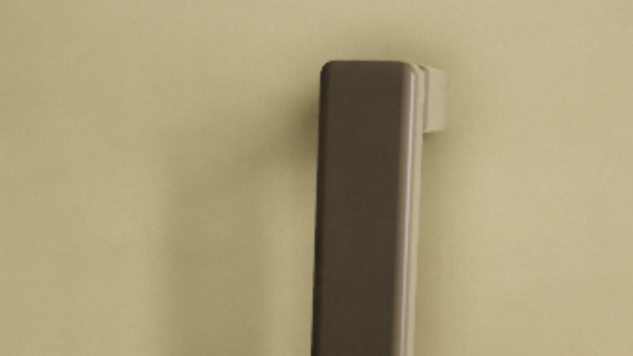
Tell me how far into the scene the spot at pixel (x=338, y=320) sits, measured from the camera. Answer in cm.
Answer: About 9.5 centimeters.
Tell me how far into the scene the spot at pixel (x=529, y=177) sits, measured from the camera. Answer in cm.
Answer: About 11.3 centimeters.
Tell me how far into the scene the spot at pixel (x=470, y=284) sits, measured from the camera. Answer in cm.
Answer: About 11.5 centimeters.
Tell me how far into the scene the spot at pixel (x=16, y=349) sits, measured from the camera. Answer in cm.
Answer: About 13.3 centimeters.
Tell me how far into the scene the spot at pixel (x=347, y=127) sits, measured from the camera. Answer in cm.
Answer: About 9.4 centimeters.
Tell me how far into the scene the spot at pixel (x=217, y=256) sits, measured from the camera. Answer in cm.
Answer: About 12.4 centimeters.
